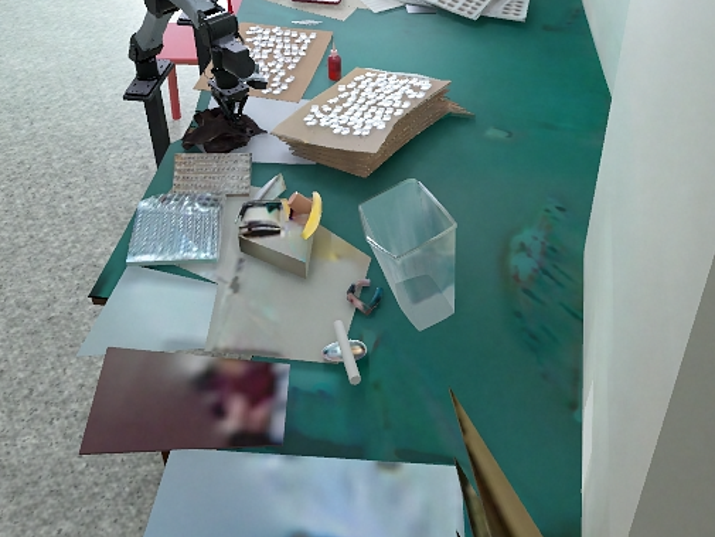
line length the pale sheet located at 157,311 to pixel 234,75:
0.66 metres
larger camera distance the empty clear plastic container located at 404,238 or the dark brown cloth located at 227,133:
the dark brown cloth
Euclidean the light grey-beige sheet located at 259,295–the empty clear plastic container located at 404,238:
0.35 metres
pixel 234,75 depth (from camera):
2.28 metres
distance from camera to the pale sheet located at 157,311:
1.97 metres
